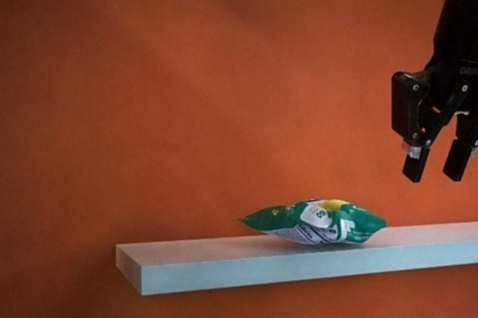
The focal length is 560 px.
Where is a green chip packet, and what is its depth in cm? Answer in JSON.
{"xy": [363, 225], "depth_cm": 61.5}
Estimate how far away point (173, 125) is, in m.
0.718
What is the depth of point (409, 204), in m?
0.857
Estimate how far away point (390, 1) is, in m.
0.839
